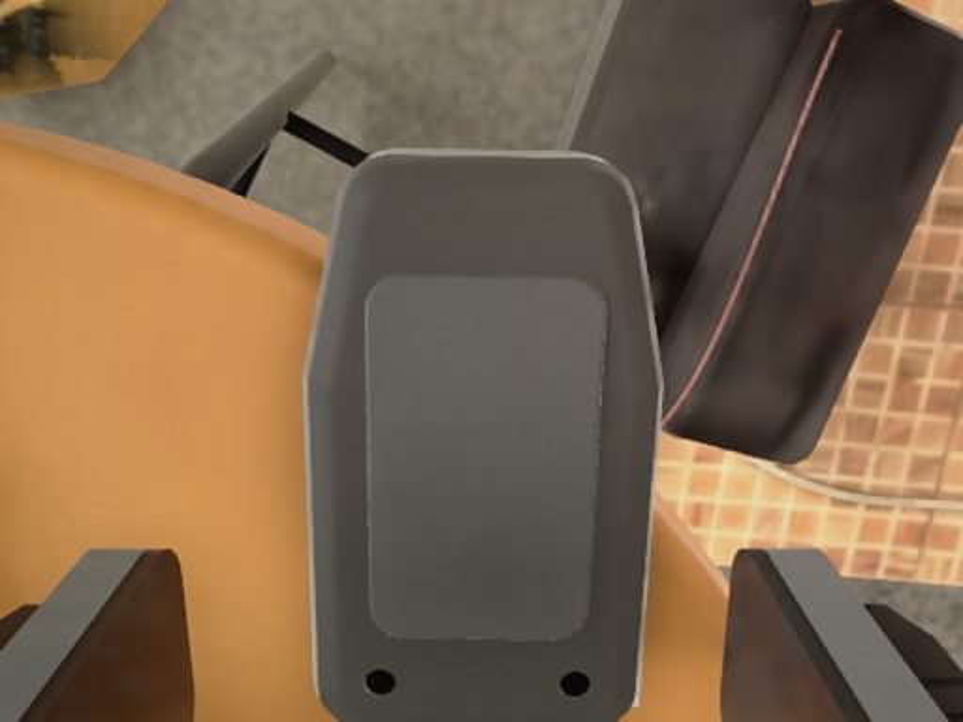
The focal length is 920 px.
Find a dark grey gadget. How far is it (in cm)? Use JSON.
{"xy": [465, 467], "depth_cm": 9.6}
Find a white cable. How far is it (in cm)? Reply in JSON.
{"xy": [869, 499], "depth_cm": 94.9}
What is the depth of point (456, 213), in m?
0.089
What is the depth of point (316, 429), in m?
0.096
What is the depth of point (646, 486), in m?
0.098
